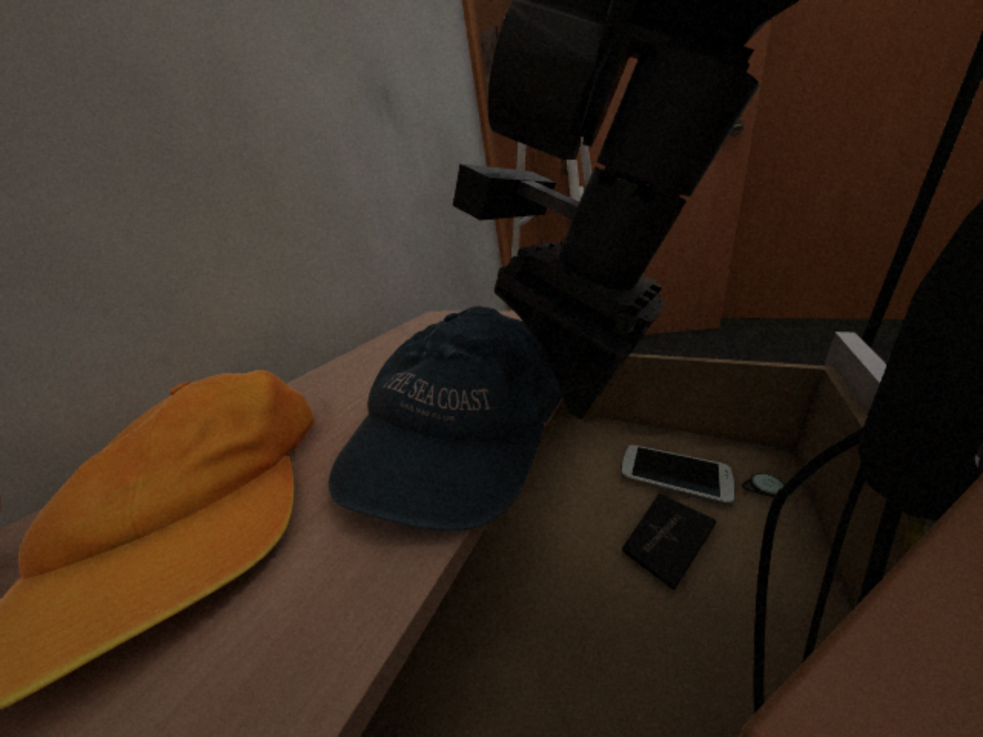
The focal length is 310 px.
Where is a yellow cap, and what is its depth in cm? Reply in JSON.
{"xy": [221, 505], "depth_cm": 21.9}
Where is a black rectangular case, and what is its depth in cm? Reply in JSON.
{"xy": [667, 548], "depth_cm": 32.8}
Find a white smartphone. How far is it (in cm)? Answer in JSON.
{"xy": [714, 475], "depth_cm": 39.7}
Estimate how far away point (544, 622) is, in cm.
29.6
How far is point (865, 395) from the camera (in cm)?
29.9
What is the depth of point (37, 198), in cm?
31.6
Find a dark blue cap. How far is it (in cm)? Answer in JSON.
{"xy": [464, 436], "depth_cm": 24.0}
